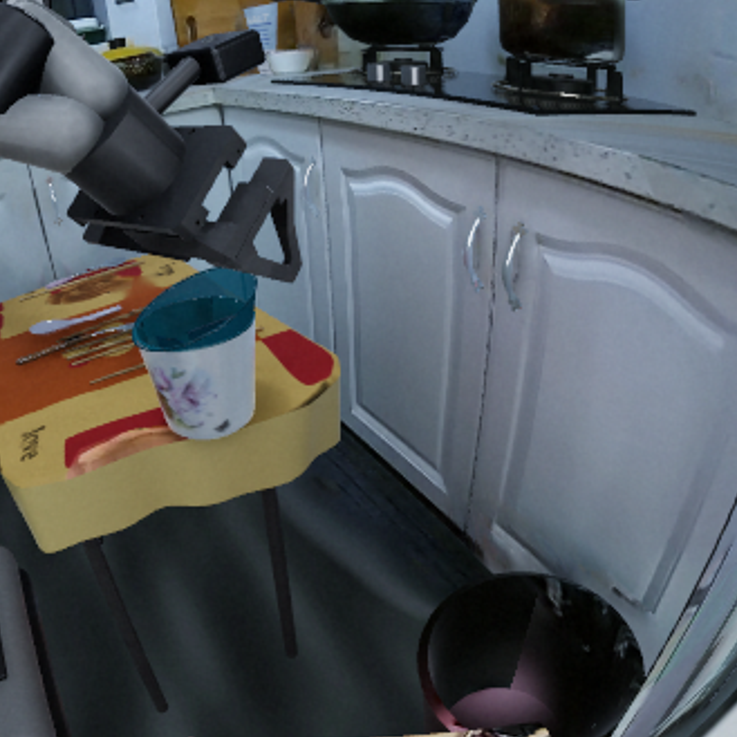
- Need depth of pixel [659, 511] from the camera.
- 68.9 cm, roughly.
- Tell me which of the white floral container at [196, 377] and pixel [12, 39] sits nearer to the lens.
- Pixel [12, 39] is closer to the camera.
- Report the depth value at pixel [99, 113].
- Its depth is about 27.1 cm.
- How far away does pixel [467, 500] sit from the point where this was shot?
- It's 105.1 cm away.
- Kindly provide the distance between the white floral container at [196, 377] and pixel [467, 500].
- Best guess: 62.1 cm.
